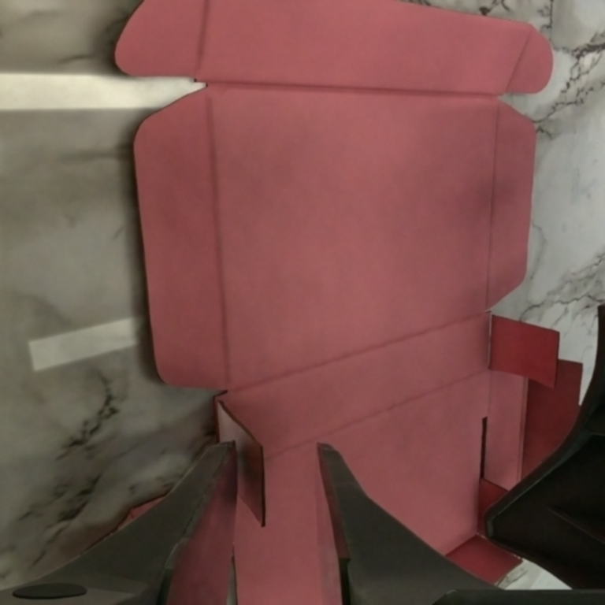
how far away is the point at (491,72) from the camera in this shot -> The depth is 196 millimeters.
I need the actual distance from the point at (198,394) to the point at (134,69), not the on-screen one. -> 81 millimeters or so.
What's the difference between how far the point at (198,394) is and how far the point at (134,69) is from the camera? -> The point at (198,394) sits 33 millimeters further back.
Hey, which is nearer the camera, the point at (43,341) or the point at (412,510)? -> That would be the point at (43,341).
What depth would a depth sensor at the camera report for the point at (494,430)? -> Looks like 247 millimeters.
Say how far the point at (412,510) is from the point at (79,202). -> About 164 millimeters apart.
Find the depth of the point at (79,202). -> Depth: 128 millimeters.
